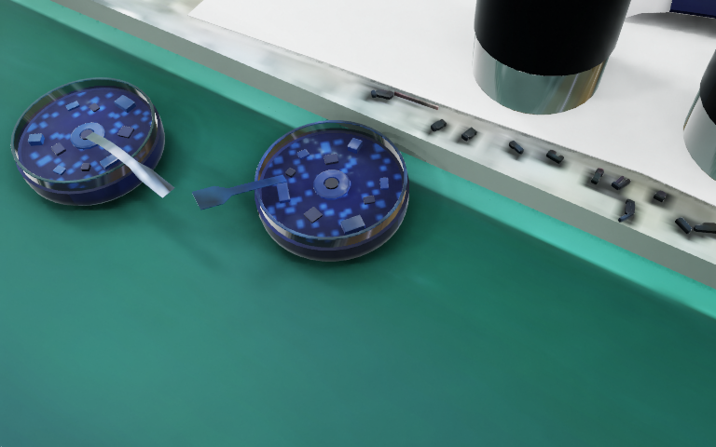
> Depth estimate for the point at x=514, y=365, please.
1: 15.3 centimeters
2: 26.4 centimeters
2
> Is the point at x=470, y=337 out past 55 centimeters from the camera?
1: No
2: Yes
1
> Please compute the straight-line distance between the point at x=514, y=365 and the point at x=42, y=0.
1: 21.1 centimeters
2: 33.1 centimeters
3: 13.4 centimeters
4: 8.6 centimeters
2
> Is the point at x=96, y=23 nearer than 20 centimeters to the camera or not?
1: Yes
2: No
2
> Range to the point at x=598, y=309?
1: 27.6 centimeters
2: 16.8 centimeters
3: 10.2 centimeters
1
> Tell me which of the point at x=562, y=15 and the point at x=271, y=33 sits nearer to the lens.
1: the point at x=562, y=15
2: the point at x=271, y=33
1
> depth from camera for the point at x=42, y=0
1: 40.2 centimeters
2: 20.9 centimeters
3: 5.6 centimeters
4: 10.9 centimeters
1
